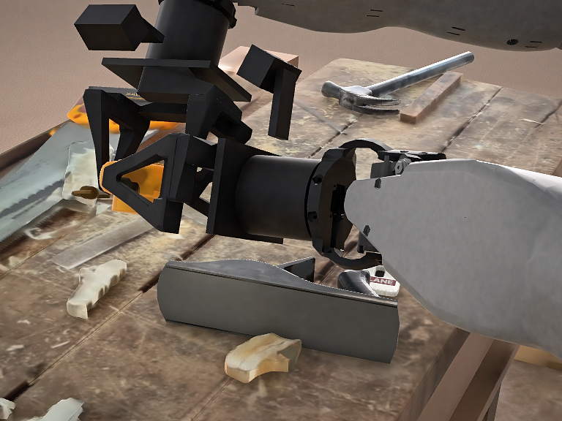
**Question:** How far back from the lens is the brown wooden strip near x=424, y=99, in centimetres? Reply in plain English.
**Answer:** It's about 140.8 cm away.

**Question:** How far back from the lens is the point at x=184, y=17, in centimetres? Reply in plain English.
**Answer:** It's about 75.6 cm away.

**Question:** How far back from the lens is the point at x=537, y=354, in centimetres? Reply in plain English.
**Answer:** It's about 232.7 cm away.

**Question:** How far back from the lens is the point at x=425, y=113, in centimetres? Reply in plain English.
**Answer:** It's about 138.3 cm away.

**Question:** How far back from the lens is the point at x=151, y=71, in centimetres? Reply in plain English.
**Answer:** It's about 74.7 cm away.

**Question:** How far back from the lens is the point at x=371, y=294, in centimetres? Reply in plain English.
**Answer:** It's about 87.3 cm away.

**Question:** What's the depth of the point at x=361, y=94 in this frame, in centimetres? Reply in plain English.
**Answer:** 137.4 cm, roughly.

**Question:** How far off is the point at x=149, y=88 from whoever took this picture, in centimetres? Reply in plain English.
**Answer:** The camera is 74.3 cm from the point at x=149, y=88.

